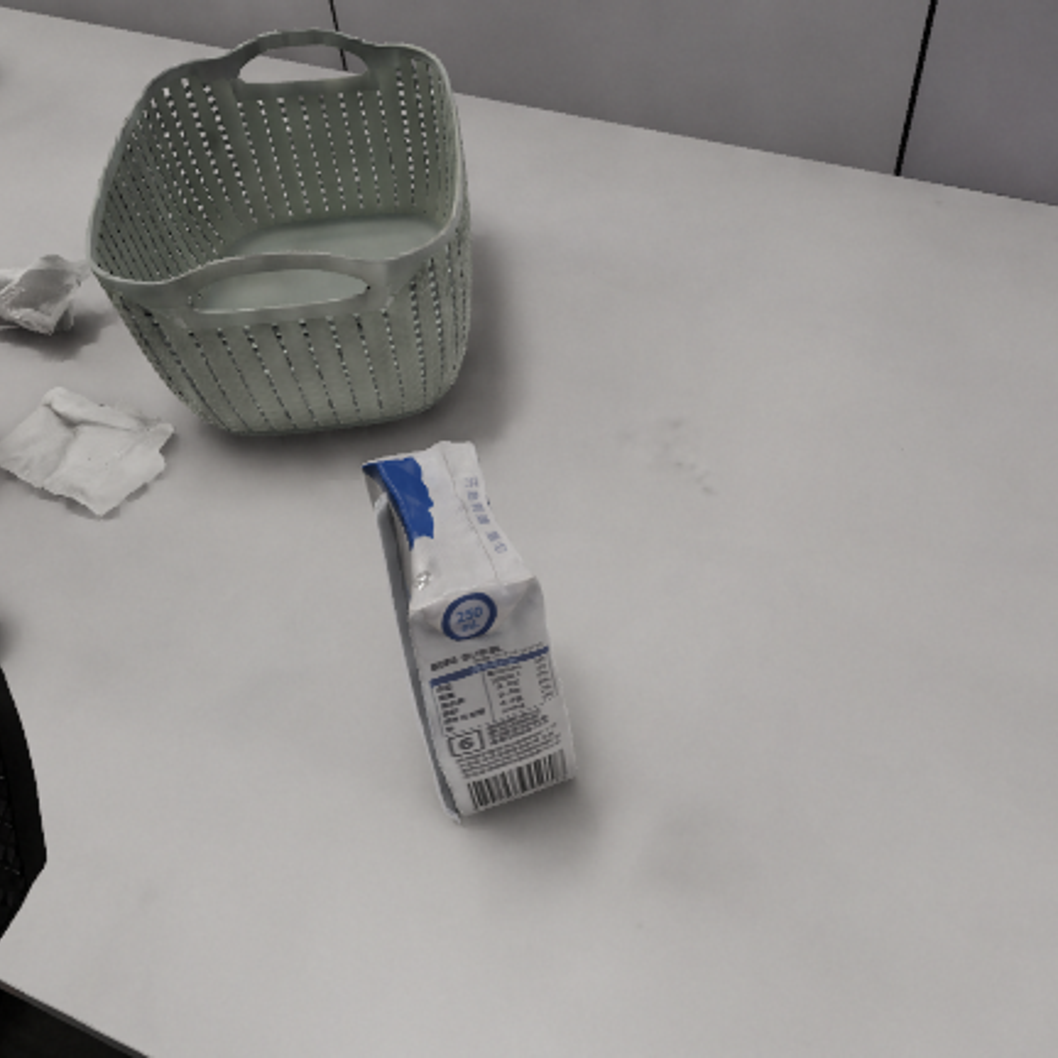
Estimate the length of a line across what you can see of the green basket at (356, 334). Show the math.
Physical size ≈ 15.7 cm
Edge pixels: (86, 250), (469, 215)
Apparent size = √((469 - 86)² + (250 - 215)²) = 385 px
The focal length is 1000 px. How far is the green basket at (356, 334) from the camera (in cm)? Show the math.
Distance from the camera = focal length · physical size / apparent size = 1000 · 15.7 / 385 = 40.8 cm
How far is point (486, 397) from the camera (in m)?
0.481
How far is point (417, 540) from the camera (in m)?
0.276
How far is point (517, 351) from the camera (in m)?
0.505
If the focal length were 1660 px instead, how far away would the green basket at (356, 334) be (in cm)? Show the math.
Distance from the camera = focal length · physical size / apparent size = 1660 · 15.7 / 385 = 67.7 cm
